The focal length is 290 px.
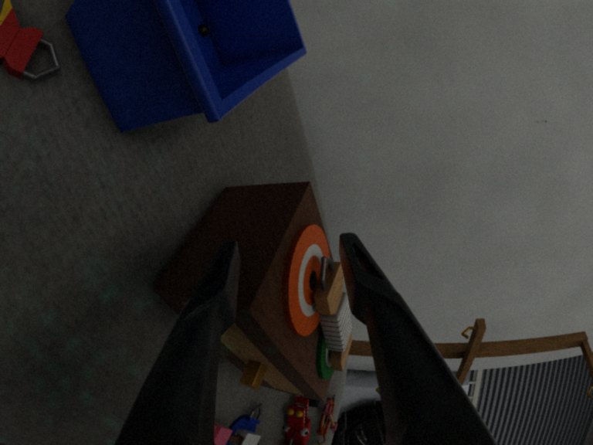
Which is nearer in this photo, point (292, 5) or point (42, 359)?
point (42, 359)

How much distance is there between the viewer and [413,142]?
0.56 m

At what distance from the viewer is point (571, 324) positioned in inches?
27.68

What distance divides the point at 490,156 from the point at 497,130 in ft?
0.21

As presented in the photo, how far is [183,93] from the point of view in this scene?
8.6 centimetres

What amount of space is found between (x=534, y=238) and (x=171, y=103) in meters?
0.85

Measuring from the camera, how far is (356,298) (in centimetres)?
7.7

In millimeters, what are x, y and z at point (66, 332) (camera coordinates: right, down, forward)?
(-99, 48, 89)

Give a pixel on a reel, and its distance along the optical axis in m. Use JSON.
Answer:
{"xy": [340, 346], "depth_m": 0.173}

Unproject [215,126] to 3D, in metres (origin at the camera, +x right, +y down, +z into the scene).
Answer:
(-0.055, -0.065, 0.181)

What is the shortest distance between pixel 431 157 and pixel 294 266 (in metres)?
0.55

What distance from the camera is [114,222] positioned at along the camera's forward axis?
11.4 cm

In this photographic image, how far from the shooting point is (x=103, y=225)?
0.11 m

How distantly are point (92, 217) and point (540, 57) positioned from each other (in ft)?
2.32

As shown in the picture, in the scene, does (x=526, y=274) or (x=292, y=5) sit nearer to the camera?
(x=292, y=5)

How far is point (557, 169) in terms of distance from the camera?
0.47 metres

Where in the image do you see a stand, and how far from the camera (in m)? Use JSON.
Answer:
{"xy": [577, 340], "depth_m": 0.211}

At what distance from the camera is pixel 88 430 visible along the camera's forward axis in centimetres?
9.1

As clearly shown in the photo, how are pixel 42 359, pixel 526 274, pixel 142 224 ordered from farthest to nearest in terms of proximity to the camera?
pixel 526 274
pixel 142 224
pixel 42 359
